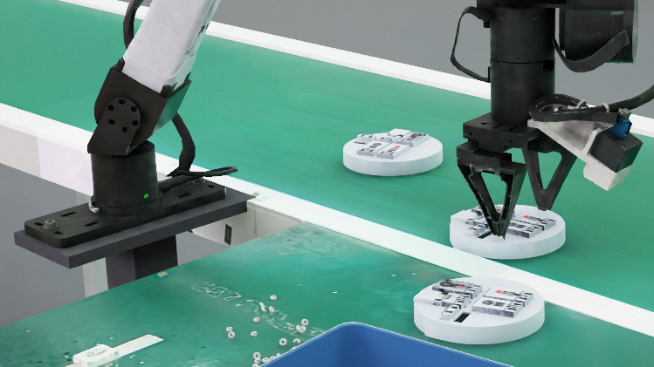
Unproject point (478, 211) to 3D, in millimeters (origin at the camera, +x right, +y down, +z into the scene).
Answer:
(142, 26, 1570)

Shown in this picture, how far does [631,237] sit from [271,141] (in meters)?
0.483

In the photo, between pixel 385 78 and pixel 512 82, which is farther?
pixel 385 78

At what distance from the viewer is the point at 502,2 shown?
145.9 cm

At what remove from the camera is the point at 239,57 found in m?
2.240

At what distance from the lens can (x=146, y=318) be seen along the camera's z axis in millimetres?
1398

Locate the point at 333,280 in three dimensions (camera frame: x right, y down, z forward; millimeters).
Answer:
(5, 84, 1463)

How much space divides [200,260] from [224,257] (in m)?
0.022

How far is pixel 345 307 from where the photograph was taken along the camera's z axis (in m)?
1.404

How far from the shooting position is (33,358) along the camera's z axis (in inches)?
52.35

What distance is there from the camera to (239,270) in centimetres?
149.3

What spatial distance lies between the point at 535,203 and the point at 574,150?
199mm

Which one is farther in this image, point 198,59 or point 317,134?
point 198,59

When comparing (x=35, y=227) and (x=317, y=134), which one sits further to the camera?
(x=317, y=134)

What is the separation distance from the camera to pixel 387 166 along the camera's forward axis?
173.8 centimetres

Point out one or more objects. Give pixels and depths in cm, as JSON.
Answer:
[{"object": "white round disc", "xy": [517, 313], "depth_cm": 133.7}, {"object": "white block", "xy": [103, 356], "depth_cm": 131.4}]

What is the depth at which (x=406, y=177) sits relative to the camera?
1.738 metres

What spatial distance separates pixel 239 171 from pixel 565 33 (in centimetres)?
46.4
